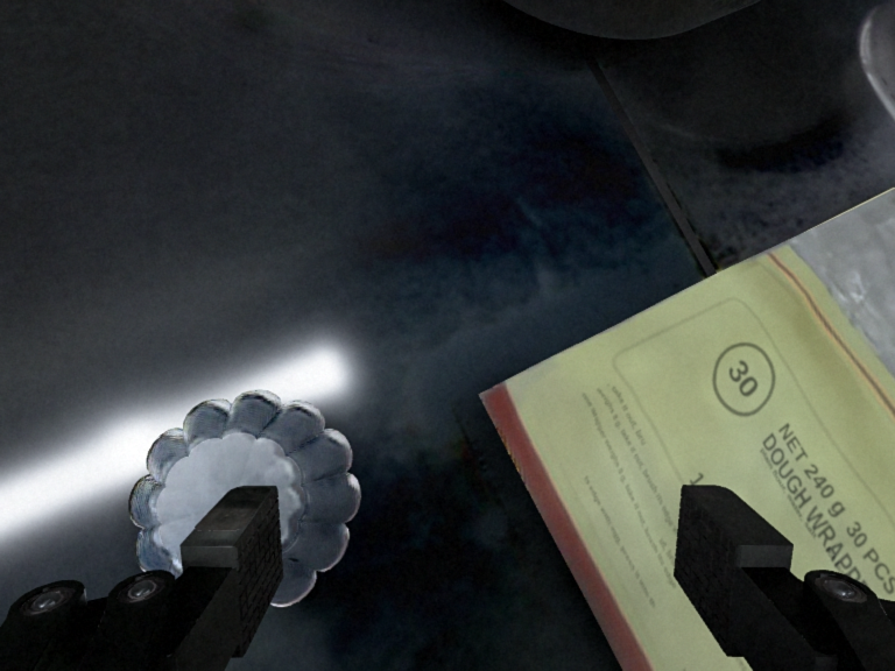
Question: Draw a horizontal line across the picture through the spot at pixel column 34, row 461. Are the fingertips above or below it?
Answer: Below

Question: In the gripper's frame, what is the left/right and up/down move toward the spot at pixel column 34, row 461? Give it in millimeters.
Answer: left 122; down 11

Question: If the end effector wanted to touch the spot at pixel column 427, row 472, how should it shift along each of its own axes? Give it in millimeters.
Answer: left 12; down 22; forward 70

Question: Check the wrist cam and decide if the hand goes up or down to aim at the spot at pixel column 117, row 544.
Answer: down

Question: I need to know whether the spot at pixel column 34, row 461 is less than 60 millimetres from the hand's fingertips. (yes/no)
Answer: No

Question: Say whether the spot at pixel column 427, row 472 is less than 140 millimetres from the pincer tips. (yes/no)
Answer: Yes

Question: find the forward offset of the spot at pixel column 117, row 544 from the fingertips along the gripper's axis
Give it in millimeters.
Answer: 48

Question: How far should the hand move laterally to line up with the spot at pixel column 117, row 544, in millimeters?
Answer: left 98

